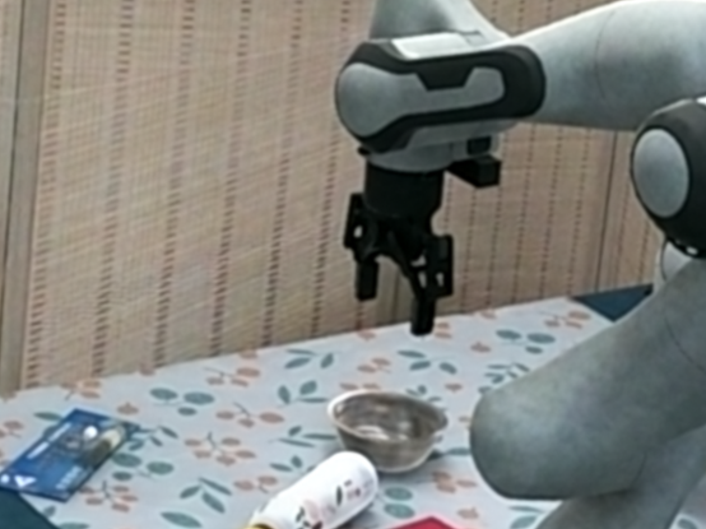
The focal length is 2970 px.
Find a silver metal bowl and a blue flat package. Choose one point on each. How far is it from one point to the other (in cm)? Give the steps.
Silver metal bowl: at (403, 441), depth: about 315.9 cm
Blue flat package: at (73, 449), depth: about 317.7 cm
Offset in the image plane: about 35.2 cm
Depth offset = 317.7 - 315.9 = 1.8 cm
Straight-line distance = sqrt(offset in the image plane^2 + depth offset^2) = sqrt(35.2^2 + 1.8^2) = 35.2 cm
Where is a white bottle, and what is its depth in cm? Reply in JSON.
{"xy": [342, 495], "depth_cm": 303.2}
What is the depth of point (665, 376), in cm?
237.7
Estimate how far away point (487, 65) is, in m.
2.479
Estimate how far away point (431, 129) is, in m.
2.597
